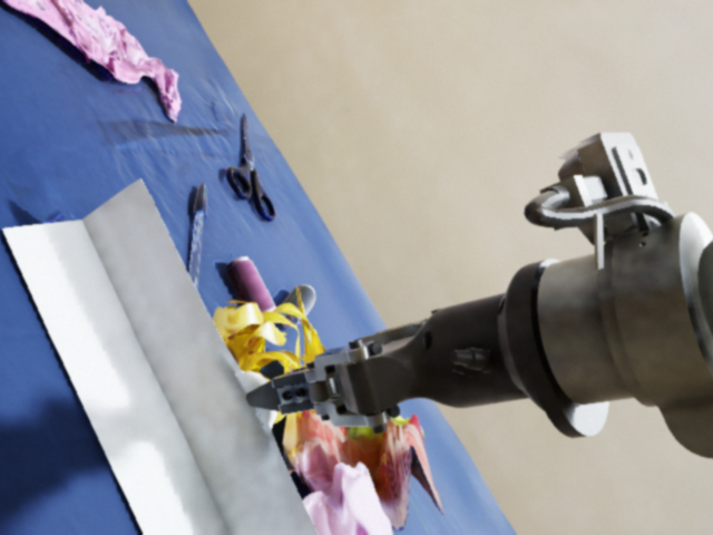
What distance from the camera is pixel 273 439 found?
479mm

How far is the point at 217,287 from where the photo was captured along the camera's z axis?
25.86 inches

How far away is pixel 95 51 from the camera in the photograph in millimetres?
692

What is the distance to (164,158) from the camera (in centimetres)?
70.4

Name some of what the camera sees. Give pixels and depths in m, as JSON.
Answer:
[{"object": "clear pen", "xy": [198, 221], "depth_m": 0.674}, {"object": "yellow measuring tape", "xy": [240, 333], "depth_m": 0.616}, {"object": "black handled scissors", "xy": [255, 187], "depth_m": 0.791}, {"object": "white paper", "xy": [100, 285], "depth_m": 0.517}]

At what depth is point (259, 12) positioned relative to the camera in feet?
4.629

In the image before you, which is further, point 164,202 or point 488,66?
point 488,66

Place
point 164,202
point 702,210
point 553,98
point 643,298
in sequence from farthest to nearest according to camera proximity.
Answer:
point 553,98 → point 702,210 → point 164,202 → point 643,298

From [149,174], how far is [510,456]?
1.932 ft

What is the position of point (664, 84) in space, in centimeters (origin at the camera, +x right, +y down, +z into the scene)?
(37.6, -22.4, 103.7)

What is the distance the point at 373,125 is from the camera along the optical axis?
1243 millimetres

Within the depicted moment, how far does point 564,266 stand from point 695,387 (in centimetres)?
7.1

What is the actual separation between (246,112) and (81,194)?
1.115 ft

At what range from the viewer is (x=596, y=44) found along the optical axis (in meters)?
1.094

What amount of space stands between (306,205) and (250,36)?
63.3cm

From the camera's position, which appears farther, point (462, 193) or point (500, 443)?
point (462, 193)

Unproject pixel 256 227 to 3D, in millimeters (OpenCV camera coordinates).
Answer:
(-90, -36, 767)

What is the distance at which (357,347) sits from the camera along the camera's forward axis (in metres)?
0.391
